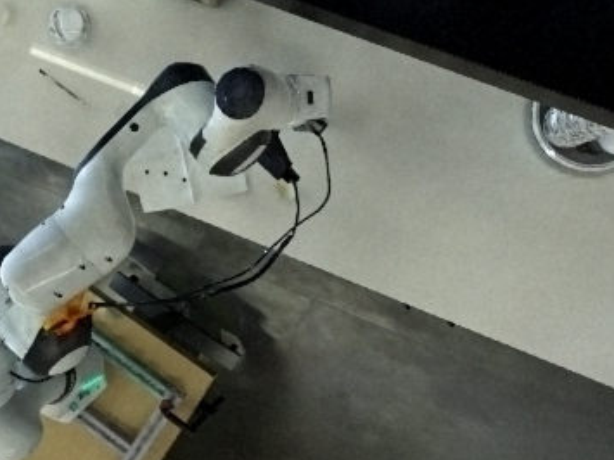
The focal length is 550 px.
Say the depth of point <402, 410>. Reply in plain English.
2.02 m from the camera.
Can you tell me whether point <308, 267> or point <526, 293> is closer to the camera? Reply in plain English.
Point <526, 293> is closer to the camera.
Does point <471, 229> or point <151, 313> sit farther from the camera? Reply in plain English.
Point <151, 313> sits farther back.
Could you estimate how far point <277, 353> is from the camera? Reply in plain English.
Around 2.08 m.
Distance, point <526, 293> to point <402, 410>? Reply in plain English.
Looks like 1.05 m.
